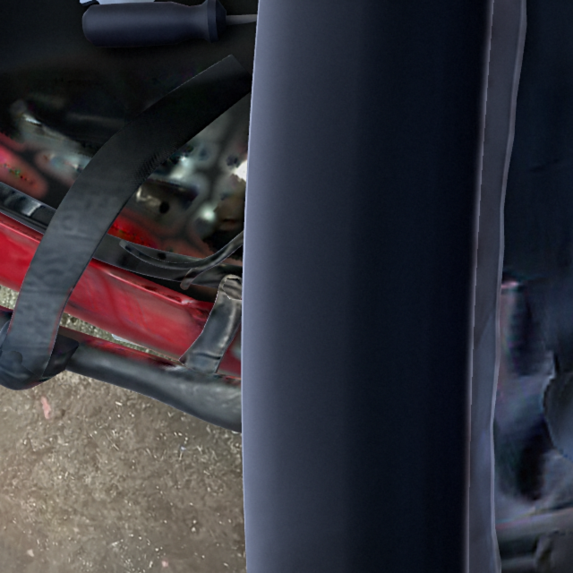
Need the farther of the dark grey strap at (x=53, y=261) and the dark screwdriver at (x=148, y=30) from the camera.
dark screwdriver
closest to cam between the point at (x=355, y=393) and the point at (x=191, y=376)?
point at (x=355, y=393)
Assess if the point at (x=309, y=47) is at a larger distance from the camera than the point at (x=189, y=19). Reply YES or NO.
NO.
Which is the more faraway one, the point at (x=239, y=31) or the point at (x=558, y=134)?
point at (x=239, y=31)
